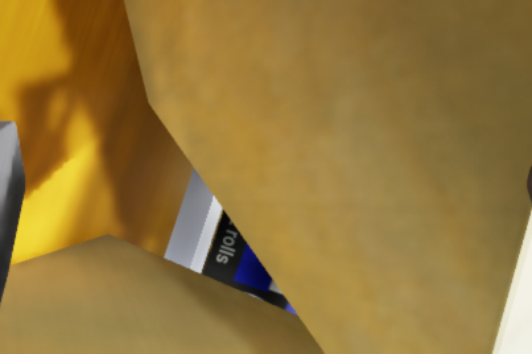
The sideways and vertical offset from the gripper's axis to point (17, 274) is 4in to the left and 7in down.
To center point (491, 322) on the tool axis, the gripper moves 2in to the right and 2in down.
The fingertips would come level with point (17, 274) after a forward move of 6in.
